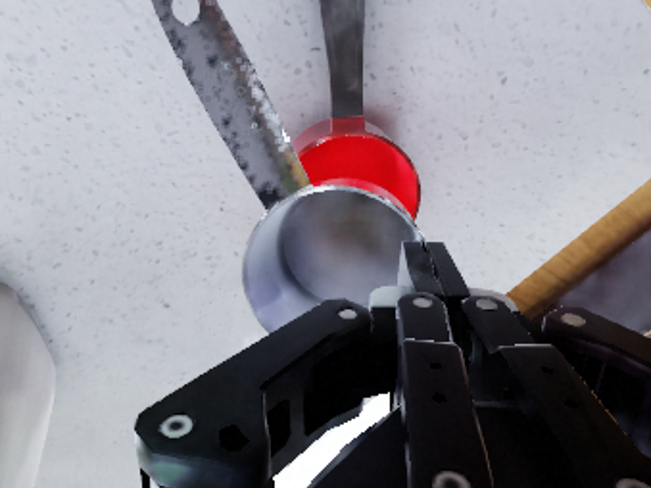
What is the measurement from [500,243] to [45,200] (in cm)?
24.1

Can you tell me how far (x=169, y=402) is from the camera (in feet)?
0.301

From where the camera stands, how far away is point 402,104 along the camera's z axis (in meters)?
0.239

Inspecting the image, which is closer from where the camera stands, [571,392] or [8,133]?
[571,392]

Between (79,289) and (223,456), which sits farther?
(79,289)

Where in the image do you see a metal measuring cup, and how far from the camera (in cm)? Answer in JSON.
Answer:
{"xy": [287, 266], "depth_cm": 20.1}

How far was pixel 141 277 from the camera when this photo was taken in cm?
28.3

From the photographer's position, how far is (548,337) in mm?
121

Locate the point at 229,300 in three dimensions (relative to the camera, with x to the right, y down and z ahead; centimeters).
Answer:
(-5.6, 3.4, 30.3)

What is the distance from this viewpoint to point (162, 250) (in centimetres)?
27.4

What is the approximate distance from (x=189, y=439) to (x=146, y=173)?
18.3 cm

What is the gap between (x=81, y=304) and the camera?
29.0cm

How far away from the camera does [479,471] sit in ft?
0.245

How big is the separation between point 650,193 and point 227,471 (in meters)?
1.716

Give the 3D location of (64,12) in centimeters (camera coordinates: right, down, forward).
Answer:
(-9.9, -8.7, 19.7)

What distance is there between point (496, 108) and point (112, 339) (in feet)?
0.817

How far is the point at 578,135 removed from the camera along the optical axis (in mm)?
261
